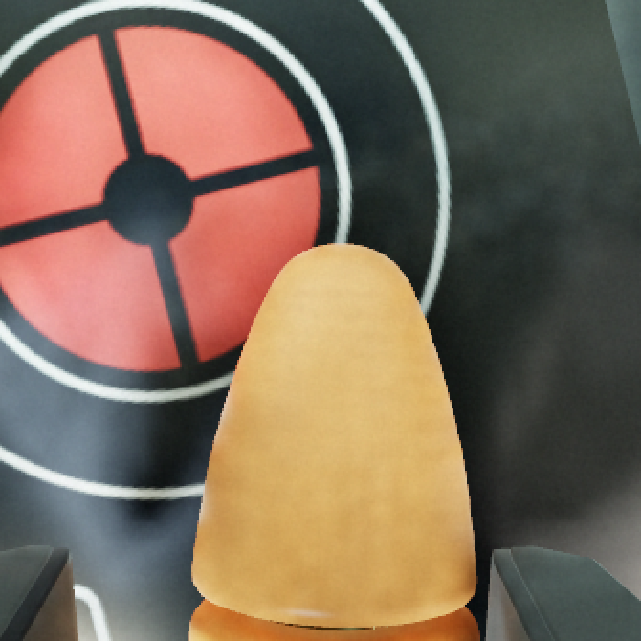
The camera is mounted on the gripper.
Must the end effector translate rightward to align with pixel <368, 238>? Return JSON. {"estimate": true}
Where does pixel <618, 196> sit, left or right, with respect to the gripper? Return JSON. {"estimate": "right"}
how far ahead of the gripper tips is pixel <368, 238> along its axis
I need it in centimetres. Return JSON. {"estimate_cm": 3.3}
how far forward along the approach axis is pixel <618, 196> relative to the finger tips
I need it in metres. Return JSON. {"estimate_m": 0.035}
